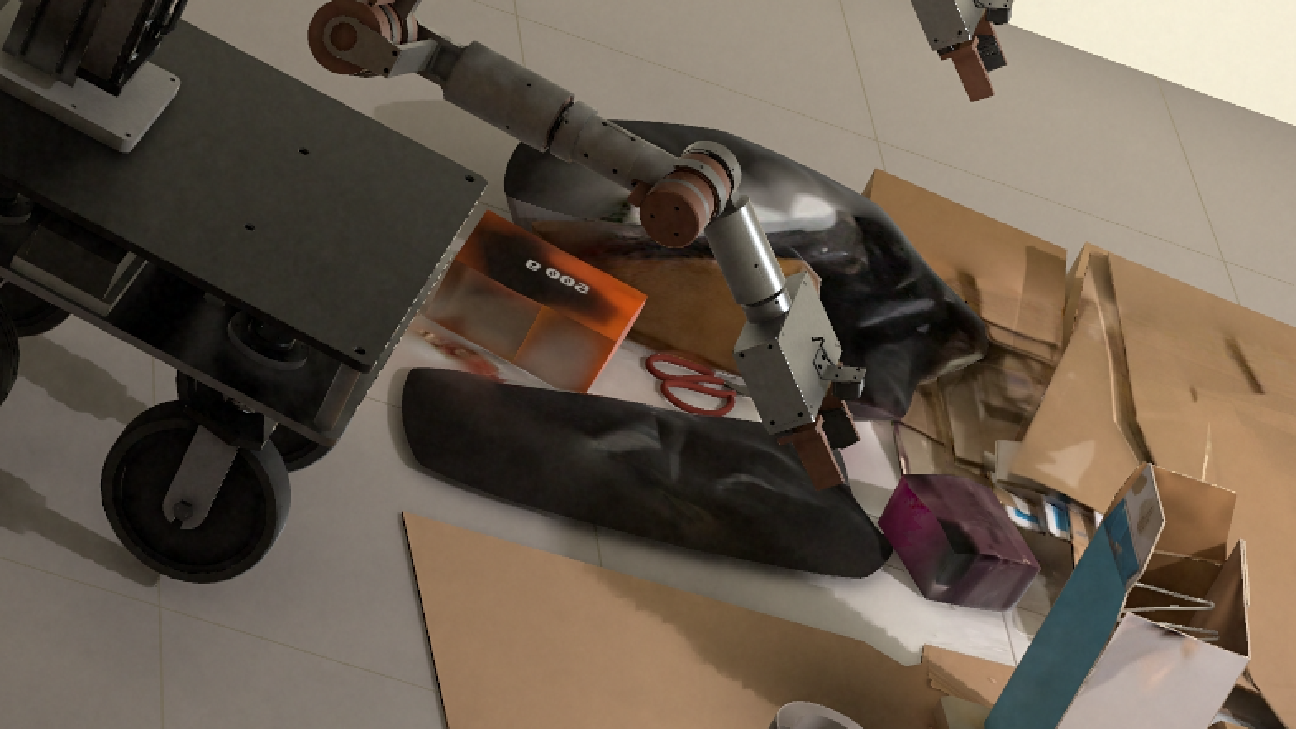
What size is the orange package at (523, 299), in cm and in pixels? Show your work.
Actual span: about 20.8 cm
Opposite edges: (453, 261), (616, 349)
Apparent span = sqrt((616 - 453)^2 + (349 - 261)^2) = 185 px
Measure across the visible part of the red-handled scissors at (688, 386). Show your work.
Actual span: about 11.3 cm
Opposite edges: (644, 365), (733, 407)
Apparent span = sqrt((733 - 644)^2 + (407 - 365)^2) = 98 px
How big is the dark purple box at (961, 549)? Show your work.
Actual span: about 18.2 cm
Opposite edges: (914, 474), (1000, 611)
Apparent span = sqrt((1000 - 914)^2 + (611 - 474)^2) = 162 px
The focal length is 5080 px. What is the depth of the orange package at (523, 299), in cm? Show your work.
Depth = focal length * actual span / apparent span = 5080 * 20.8 / 185 = 571.2 cm
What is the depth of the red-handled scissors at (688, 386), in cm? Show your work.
Depth = focal length * actual span / apparent span = 5080 * 11.3 / 98 = 585.8 cm
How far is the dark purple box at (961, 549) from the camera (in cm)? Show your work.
Depth = focal length * actual span / apparent span = 5080 * 18.2 / 162 = 570.7 cm
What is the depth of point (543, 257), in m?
5.80
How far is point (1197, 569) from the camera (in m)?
5.37
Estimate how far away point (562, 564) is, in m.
5.42
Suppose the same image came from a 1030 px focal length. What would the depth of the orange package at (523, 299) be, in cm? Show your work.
Depth = focal length * actual span / apparent span = 1030 * 20.8 / 185 = 115.8 cm
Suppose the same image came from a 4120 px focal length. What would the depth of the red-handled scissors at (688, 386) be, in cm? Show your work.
Depth = focal length * actual span / apparent span = 4120 * 11.3 / 98 = 475.1 cm
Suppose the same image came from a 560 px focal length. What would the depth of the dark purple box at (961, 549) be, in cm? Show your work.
Depth = focal length * actual span / apparent span = 560 * 18.2 / 162 = 62.9 cm
